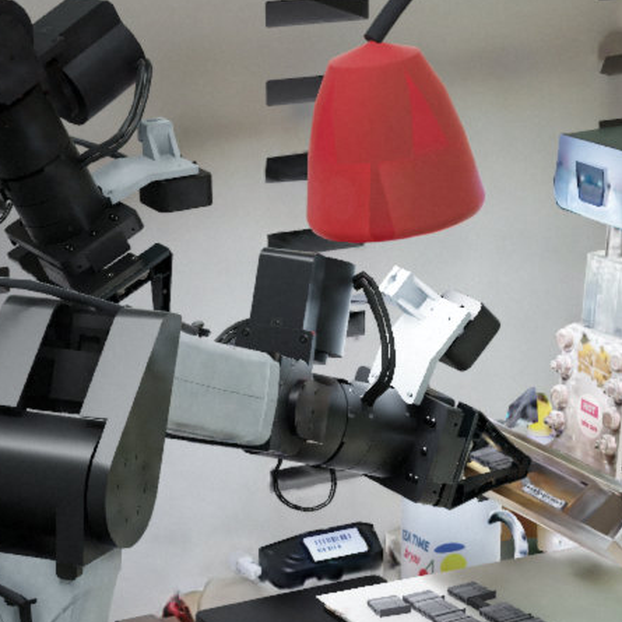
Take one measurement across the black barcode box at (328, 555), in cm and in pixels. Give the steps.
Real size ~ 12.1 cm
Edge pixels: (237, 571), (381, 547)
Apparent size = sqrt((381 - 237)**2 + (571 - 547)**2) = 146 px
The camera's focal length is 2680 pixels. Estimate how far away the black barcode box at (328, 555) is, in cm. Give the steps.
Depth = focal length * real size / apparent size = 2680 * 12.1 / 146 = 222.1 cm
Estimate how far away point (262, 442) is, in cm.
155.2
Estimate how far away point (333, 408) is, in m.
1.657
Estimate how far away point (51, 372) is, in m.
1.387
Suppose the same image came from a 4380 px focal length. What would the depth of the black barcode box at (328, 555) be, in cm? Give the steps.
Depth = focal length * real size / apparent size = 4380 * 12.1 / 146 = 363.0 cm
